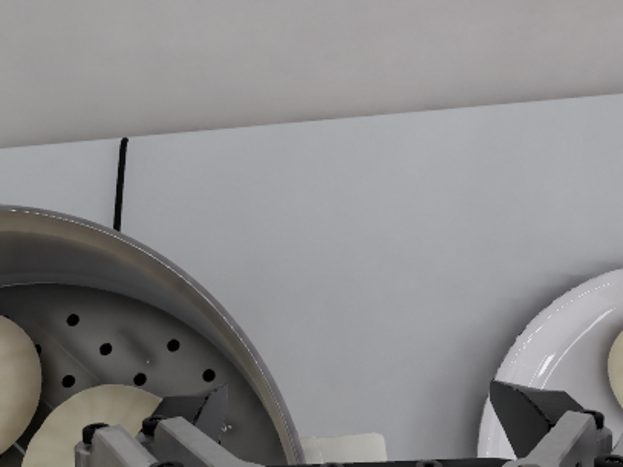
From the viewpoint of this photo, the spot at x=0, y=417 is 30.7 centimeters away.
Judging by eye, the spot at x=179, y=144 is 56.6 centimeters from the camera.
The z-distance from the camera to the spot at x=404, y=406 is 46.9 centimeters.
The Euclidean distance from the spot at x=404, y=406 to the spot at x=0, y=417 measures 26.6 centimeters.
Between the spot at x=397, y=215 and the spot at x=135, y=325, the lens is nearest to the spot at x=135, y=325.
The distance between the camera and the spot at x=519, y=231 comes out to 52.4 centimeters.
Measured from the camera, the spot at x=479, y=277 is 50.8 centimeters away.
